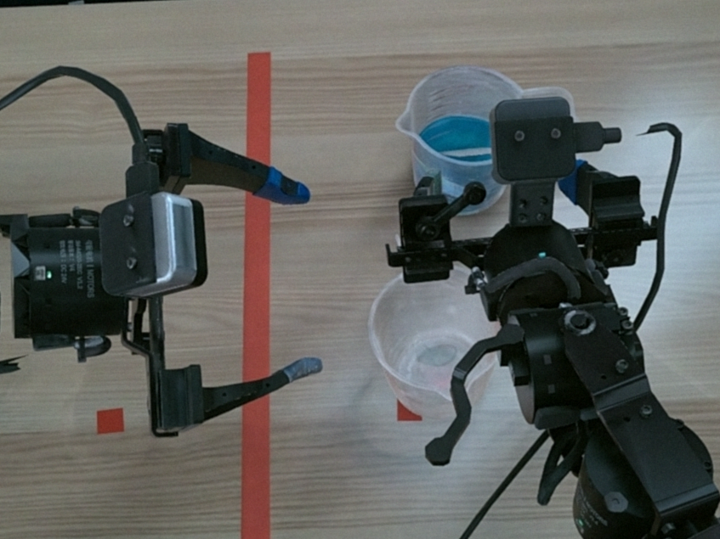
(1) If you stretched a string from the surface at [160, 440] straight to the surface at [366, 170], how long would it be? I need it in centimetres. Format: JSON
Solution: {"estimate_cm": 27.2}
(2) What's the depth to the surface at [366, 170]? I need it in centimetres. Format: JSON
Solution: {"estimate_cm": 85.8}
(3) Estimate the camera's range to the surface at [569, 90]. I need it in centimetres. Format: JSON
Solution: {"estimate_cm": 88.7}
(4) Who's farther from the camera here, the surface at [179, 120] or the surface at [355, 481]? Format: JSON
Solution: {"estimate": "surface at [179, 120]"}
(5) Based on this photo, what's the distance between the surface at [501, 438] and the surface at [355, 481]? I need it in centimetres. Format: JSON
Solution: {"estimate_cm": 10.9}
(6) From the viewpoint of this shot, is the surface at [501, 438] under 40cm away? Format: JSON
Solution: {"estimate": false}
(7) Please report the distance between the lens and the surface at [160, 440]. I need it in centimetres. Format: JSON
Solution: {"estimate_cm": 76.1}
